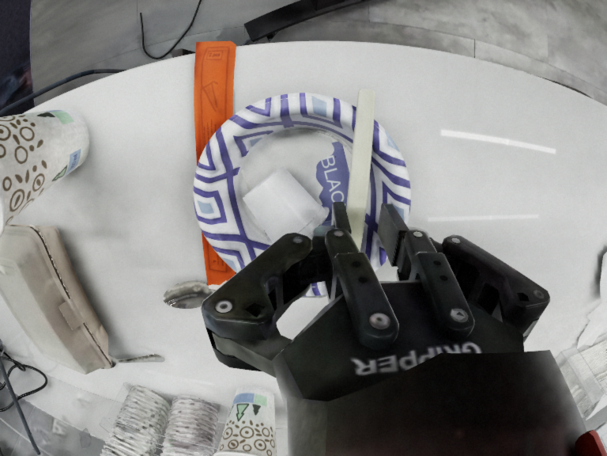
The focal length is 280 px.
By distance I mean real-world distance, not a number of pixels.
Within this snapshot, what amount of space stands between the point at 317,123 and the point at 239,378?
34.8 centimetres

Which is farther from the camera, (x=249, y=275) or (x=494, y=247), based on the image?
(x=494, y=247)

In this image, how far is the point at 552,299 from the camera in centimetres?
29.0

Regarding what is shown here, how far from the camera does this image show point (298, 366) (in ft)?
0.217

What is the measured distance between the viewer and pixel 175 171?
211 millimetres

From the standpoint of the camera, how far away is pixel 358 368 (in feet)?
0.213

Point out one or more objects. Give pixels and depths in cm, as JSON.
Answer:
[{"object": "pale plastic knife", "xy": [357, 222], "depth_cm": 18.8}, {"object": "clear plastic container", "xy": [156, 430], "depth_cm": 32.5}, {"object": "loose napkins", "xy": [599, 313], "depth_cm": 32.0}, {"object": "coffee pod", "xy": [266, 199], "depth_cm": 17.6}, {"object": "rectangular container", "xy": [53, 329], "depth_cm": 21.5}]

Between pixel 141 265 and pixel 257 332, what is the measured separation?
23.8 cm

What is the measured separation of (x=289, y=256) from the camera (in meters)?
0.109

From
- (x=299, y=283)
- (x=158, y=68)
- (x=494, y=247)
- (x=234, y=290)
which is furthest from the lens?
(x=494, y=247)

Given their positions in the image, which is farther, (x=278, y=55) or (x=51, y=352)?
(x=51, y=352)

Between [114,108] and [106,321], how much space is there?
0.952 feet

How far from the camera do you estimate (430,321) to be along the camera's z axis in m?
0.079

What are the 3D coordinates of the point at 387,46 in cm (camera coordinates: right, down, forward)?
(6.0, -13.0, 16.4)

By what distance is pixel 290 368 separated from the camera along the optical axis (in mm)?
66

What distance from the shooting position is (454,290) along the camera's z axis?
82 millimetres

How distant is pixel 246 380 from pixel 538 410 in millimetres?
397

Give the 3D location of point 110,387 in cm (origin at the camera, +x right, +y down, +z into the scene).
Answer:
(-40.7, 33.5, 42.0)
